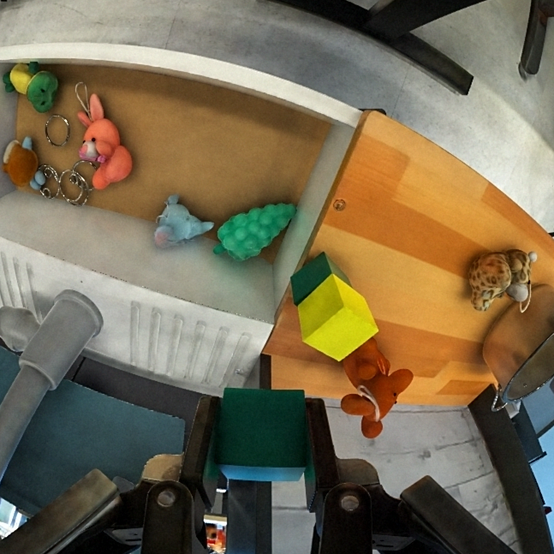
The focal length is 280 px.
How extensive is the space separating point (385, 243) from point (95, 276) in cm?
21.2

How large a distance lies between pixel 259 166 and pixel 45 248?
199mm

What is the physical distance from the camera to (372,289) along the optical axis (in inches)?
7.83

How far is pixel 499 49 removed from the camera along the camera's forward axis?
0.460 metres

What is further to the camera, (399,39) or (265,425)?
(399,39)

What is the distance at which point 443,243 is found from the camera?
0.180 m

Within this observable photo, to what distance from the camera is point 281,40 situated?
507mm

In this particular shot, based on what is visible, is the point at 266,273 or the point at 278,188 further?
the point at 266,273

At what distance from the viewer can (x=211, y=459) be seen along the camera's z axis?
0.238 feet

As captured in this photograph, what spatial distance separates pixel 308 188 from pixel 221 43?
0.578 m

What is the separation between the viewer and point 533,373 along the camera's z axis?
0.232 m

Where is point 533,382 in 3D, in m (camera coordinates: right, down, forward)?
(0.308, 0.130, 0.225)

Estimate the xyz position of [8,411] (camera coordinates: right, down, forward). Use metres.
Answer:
(-0.163, 0.086, 0.103)

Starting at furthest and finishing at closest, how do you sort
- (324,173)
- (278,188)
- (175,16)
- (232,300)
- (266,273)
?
(175,16) → (266,273) → (278,188) → (232,300) → (324,173)

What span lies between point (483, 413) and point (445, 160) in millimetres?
359

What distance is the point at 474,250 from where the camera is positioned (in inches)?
7.24

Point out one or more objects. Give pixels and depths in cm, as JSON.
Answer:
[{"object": "green cube", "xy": [279, 442], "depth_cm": 8.0}, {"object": "orange brown plush toy", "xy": [363, 360], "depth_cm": 21.4}, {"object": "light blue plush toy", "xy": [175, 217], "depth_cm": 24.2}, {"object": "yellow cube", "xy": [320, 314], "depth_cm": 14.1}, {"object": "silver metal pot", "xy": [523, 360], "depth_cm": 18.0}, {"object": "tap spout", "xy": [31, 380], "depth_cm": 12.8}]

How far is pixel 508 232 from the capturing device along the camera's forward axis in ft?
0.576
